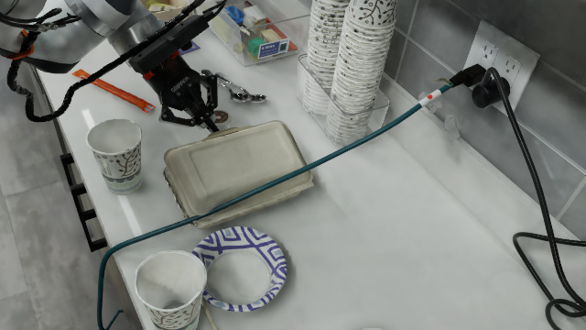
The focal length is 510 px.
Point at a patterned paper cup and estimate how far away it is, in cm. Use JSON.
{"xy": [168, 272], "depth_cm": 70.4}
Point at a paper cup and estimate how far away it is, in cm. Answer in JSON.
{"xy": [118, 175], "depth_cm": 84.9}
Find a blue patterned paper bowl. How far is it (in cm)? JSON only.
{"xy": [249, 256], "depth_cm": 82.3}
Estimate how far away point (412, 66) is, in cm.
97.3
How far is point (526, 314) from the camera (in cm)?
79.4
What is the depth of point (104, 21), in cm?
72.7
